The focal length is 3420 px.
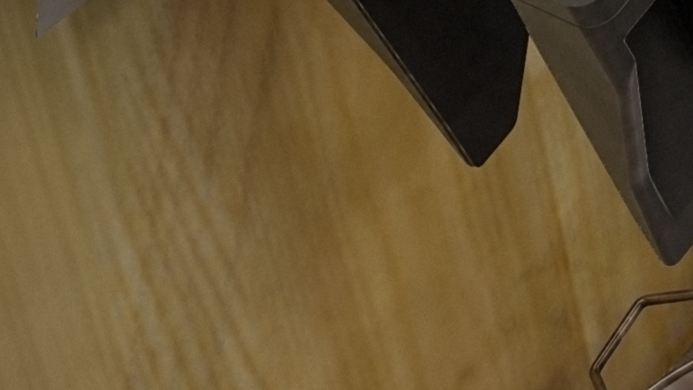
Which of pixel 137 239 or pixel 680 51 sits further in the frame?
pixel 137 239

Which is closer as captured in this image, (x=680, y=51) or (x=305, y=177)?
(x=680, y=51)

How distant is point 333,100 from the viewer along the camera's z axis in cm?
69.9

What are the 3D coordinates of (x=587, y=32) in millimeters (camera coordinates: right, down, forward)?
(37, -25, 522)

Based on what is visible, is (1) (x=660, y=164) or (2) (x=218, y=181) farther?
(2) (x=218, y=181)

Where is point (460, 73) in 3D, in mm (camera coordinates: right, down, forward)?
(20, -22, 611)

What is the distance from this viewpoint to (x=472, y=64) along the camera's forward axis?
61.3cm

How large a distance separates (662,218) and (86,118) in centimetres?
11.9

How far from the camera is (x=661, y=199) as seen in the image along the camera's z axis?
1.888 feet

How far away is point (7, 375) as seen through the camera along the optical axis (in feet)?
2.07

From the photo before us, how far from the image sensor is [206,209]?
67.1 centimetres

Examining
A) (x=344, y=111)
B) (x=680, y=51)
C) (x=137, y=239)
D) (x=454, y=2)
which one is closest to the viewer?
(x=680, y=51)

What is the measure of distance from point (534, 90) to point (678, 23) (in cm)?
20.0

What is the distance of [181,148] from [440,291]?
3.94 inches

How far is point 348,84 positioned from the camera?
70.3cm

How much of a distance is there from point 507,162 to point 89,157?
142 millimetres

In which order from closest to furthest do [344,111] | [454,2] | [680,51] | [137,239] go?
[680,51] < [454,2] < [137,239] < [344,111]

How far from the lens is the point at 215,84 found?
667mm

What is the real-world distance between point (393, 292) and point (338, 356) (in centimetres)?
2.2

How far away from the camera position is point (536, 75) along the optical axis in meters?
0.76

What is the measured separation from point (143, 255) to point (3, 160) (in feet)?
0.15

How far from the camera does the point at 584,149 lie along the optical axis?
2.560 ft

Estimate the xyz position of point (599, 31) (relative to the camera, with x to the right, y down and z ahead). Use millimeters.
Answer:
(39, -25, 521)
